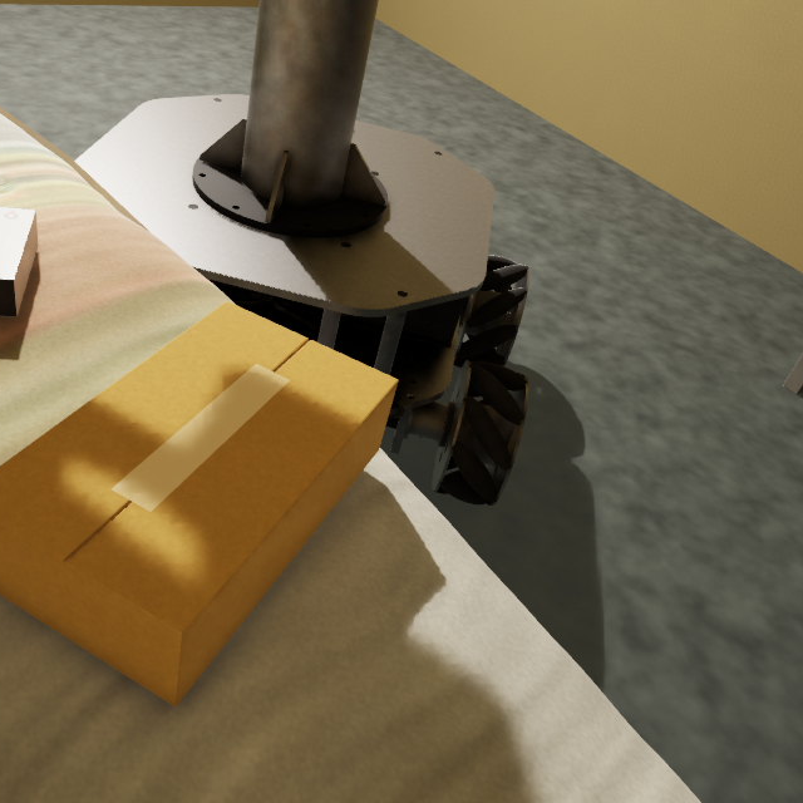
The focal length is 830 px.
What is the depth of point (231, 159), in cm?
105.1
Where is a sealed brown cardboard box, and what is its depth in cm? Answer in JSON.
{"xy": [70, 543], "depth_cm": 34.0}
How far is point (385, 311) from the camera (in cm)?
88.1
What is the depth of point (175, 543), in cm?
34.8
